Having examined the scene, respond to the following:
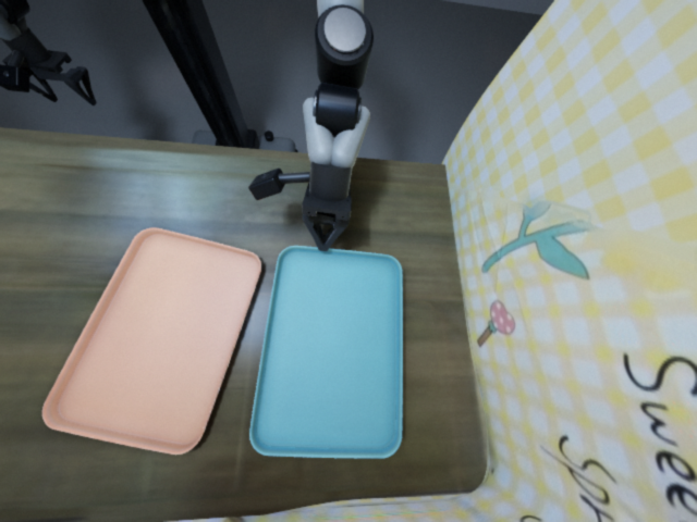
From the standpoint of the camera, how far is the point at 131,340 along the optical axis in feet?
1.217

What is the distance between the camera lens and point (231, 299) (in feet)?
1.330

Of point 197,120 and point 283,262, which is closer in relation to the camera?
point 283,262

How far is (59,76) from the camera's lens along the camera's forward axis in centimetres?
55.5

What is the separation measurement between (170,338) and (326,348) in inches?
9.69

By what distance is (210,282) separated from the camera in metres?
0.409

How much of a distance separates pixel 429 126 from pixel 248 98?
1128 mm

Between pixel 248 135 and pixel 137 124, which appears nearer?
pixel 248 135

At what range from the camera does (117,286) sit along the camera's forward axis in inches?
15.21

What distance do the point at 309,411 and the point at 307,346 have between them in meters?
0.092

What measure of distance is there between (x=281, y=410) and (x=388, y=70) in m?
2.026

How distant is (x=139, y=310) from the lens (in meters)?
0.384

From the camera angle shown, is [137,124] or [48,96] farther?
[137,124]

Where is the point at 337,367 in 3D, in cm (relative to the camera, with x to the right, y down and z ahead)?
(-1.8, 16.7, 37.7)

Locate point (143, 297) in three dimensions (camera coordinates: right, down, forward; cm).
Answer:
(-33.4, 5.9, 39.0)

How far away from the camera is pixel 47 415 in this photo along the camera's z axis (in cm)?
32.5

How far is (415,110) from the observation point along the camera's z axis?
1564 mm
